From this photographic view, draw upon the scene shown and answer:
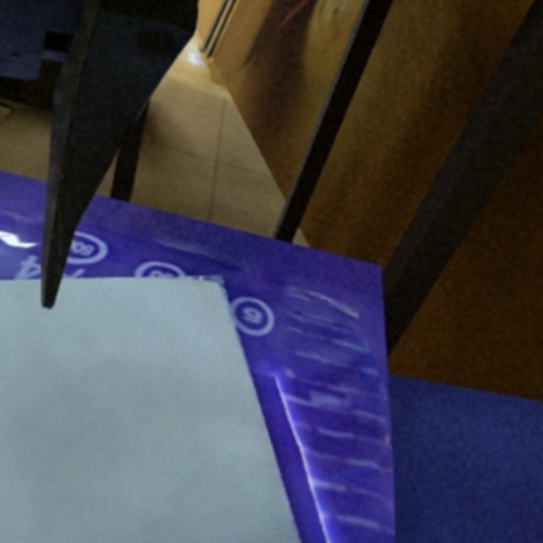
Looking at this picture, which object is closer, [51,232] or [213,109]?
[51,232]

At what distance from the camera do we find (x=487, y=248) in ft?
2.612

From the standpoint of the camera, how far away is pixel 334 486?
13.22 inches

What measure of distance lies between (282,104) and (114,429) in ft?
4.494

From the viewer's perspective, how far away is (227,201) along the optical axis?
1360 mm

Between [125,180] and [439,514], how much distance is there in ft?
2.994

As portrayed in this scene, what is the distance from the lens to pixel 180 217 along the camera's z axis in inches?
19.01

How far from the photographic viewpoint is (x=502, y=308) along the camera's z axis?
0.763m

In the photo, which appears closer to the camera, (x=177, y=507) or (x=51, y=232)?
(x=51, y=232)

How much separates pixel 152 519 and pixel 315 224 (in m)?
1.067

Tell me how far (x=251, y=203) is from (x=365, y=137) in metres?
0.383

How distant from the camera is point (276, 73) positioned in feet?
5.214

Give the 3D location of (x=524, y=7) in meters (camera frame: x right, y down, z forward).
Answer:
(0.361, -0.378, 0.763)

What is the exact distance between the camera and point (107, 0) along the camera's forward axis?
10.4 centimetres

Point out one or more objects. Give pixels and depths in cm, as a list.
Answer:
- pale grey paper sheet [85, 442]: 28.1 cm

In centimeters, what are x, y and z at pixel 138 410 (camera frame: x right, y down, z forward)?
(-7.5, 7.8, 30.5)

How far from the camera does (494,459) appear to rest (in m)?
0.473

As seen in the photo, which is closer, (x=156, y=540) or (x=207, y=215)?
(x=156, y=540)
